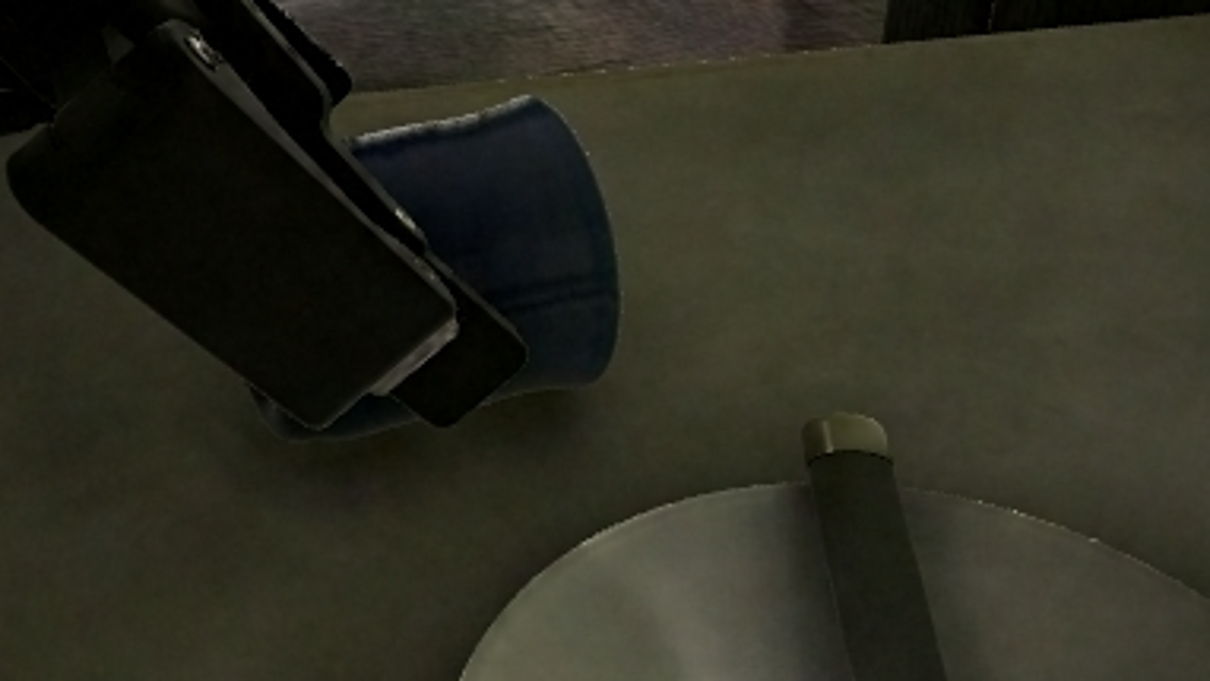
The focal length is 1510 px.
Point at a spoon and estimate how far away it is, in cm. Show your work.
Position in the image: (875, 555)
Opposite edges: (827, 561), (912, 540)
Apparent span = sqrt((912 - 827)^2 + (561 - 540)^2) = 88 px
Actual span: about 1.4 cm
Depth = focal length * actual span / apparent span = 1510 * 1.4 / 88 = 24.0 cm
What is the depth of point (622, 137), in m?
0.44
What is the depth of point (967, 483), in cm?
30.1
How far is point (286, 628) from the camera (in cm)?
26.2
